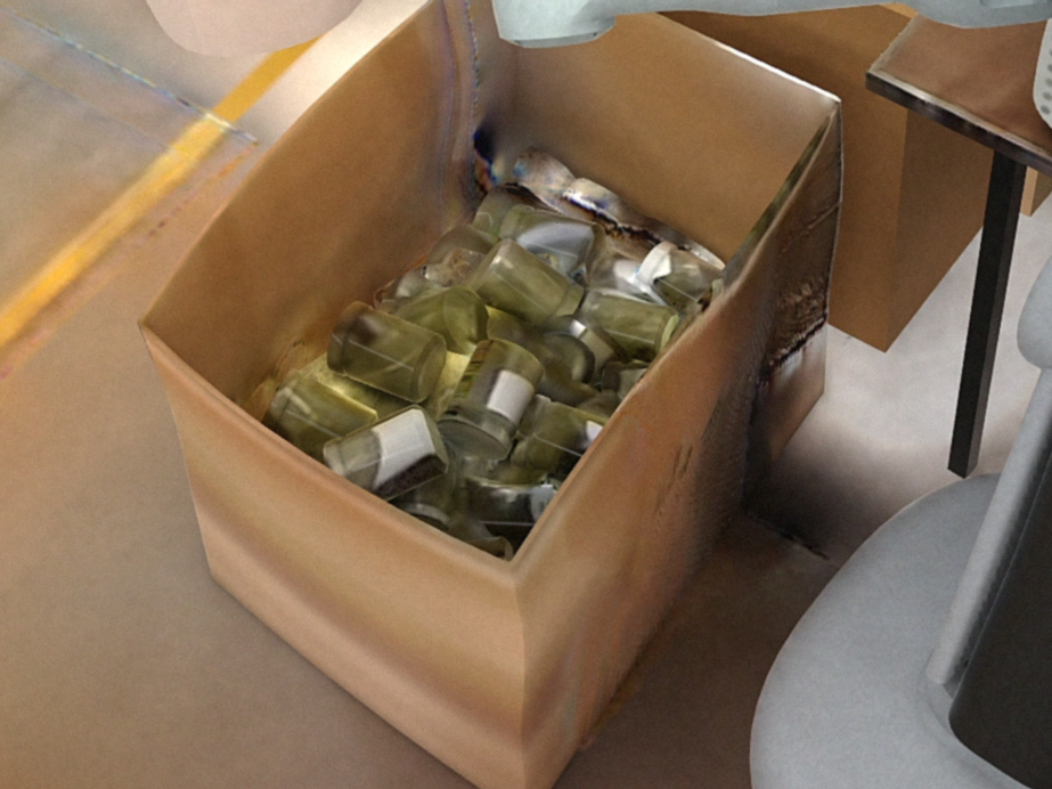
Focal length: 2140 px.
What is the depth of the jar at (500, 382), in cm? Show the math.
Actual size ≈ 13.6 cm
Edges: (466, 451), (519, 345)
Apparent size = √((519 − 466)² + (451 − 345)²) = 119 px
Distance from the camera = focal length × actual size ÷ apparent size = 2140 × 13.6 ÷ 119 = 244.6 cm
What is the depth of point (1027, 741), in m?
2.02
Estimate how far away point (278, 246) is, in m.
2.35
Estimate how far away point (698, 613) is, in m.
2.55
